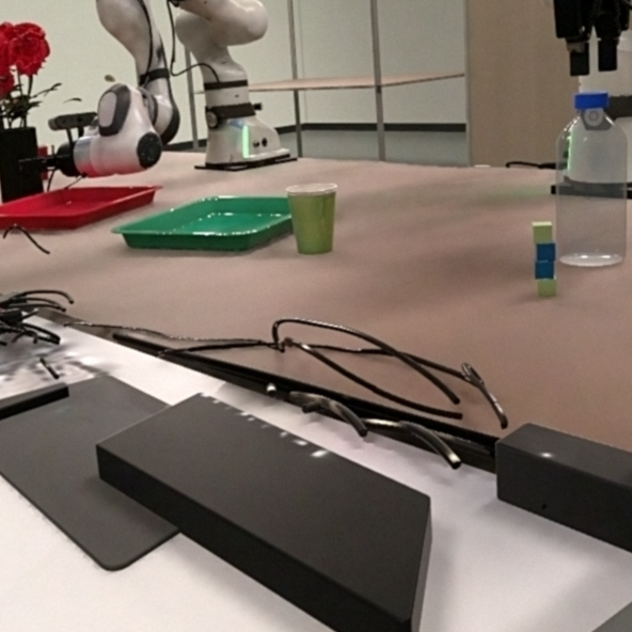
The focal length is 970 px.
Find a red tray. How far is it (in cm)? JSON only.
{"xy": [103, 202], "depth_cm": 202.8}
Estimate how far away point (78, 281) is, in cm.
132.8
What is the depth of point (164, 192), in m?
2.112
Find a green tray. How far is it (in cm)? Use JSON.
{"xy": [257, 214], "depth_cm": 171.9}
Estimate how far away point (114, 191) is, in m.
2.018
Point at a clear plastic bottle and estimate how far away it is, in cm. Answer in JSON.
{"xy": [577, 163], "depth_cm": 114.0}
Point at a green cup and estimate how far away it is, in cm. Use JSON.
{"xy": [316, 207], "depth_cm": 134.3}
